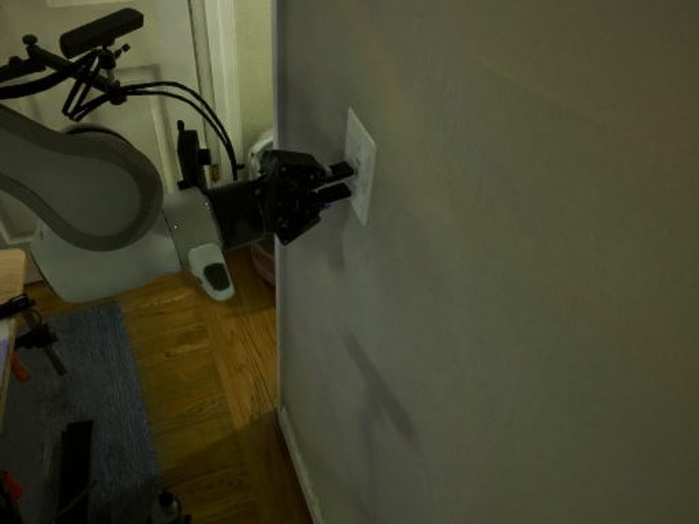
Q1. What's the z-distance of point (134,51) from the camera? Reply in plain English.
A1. Roughly 1.652 metres.

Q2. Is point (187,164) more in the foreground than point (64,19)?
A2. Yes.

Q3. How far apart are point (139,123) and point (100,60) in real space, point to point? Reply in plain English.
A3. That's roughly 1.372 metres.

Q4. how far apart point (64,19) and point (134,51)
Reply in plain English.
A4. approx 0.189 metres

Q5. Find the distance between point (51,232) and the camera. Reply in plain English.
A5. Roughly 0.578 metres.

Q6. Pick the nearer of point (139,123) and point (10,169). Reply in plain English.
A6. Pretty sure it's point (10,169).

